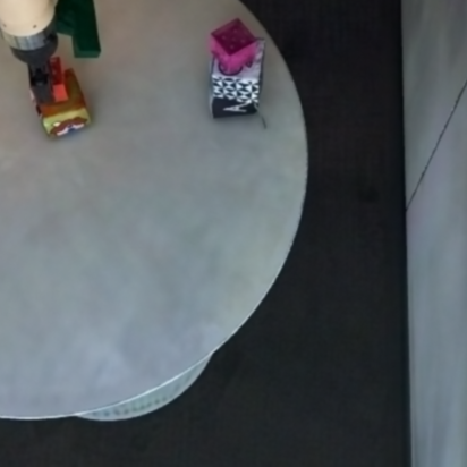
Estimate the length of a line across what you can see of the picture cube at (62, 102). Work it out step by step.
Actual size ≈ 8.2 cm
Endpoints: (37, 113), (82, 95)
Apparent size = √((82 − 37)² + (113 − 95)²) = 48 px
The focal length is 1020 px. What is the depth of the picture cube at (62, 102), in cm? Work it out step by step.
Depth = focal length × actual size ÷ apparent size = 1020 × 8.2 ÷ 48 = 174.2 cm
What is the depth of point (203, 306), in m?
1.69
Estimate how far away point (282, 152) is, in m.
1.78
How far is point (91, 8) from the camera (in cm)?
155.2
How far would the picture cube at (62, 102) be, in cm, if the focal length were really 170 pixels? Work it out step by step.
Depth = focal length × actual size ÷ apparent size = 170 × 8.2 ÷ 48 = 29.0 cm
